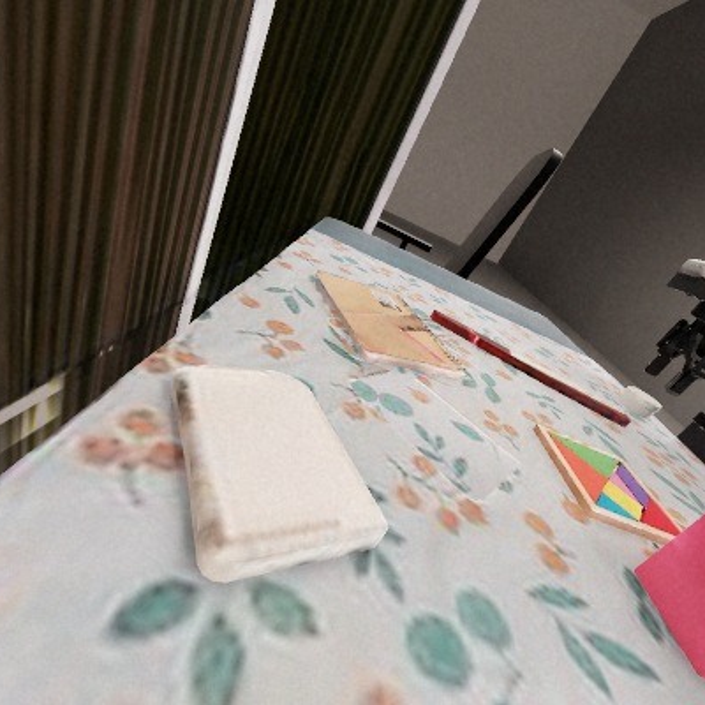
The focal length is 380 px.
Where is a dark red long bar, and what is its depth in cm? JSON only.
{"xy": [531, 371], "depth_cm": 58.5}
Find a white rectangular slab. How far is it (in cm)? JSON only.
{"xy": [281, 471], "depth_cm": 21.2}
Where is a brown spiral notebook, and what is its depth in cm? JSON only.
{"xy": [379, 314], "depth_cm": 51.3}
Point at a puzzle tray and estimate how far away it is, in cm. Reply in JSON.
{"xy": [607, 513], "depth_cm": 33.2}
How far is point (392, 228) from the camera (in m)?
1.59
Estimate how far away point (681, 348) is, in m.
0.63
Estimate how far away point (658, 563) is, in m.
0.28
